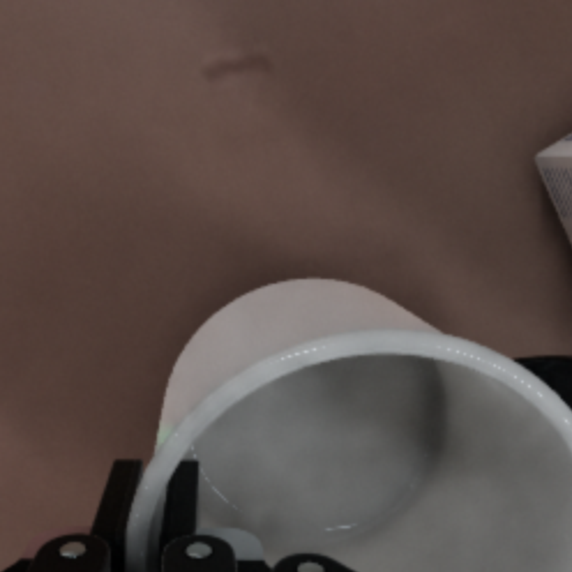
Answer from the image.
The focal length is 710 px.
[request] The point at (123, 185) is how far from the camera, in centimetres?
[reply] 22.2
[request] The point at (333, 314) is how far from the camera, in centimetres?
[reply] 15.3
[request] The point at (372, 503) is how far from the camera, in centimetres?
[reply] 22.1
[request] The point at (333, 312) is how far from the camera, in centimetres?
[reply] 15.5
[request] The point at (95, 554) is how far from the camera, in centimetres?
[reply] 11.2
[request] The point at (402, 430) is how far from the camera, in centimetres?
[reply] 21.9
